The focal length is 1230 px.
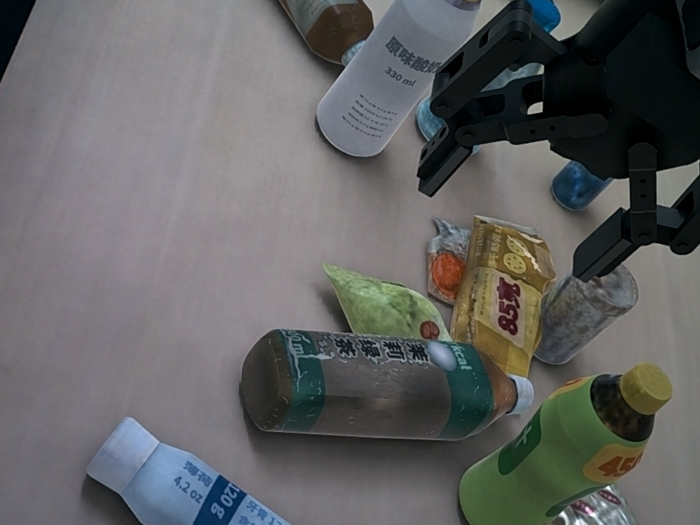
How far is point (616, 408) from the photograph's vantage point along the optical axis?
76.8 centimetres

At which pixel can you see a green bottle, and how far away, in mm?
(599,426), 771 mm

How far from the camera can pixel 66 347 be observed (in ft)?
2.609

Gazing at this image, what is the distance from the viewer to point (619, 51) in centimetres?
46.0

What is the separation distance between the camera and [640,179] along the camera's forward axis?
0.554 meters

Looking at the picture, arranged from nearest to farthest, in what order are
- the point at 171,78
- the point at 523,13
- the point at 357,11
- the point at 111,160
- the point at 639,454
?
the point at 523,13 < the point at 639,454 < the point at 111,160 < the point at 171,78 < the point at 357,11

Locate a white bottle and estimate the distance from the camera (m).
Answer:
[383, 97], 0.999 m

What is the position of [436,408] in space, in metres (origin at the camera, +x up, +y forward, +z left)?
(-0.101, 0.847, -0.060)

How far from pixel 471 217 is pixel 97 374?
409 millimetres

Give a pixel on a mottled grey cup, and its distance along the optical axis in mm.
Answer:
(572, 334), 980 mm

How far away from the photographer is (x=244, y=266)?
0.914 m

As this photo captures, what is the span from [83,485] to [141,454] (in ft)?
0.152

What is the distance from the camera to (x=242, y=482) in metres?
0.799

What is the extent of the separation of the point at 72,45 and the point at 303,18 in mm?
227

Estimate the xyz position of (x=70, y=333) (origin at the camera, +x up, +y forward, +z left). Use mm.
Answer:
(-46, 803, 183)

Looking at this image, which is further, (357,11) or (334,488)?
(357,11)

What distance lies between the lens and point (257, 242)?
0.936 metres

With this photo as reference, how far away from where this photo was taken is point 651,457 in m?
1.008

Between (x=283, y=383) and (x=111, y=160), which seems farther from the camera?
(x=111, y=160)

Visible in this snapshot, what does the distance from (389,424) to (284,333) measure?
0.100 meters
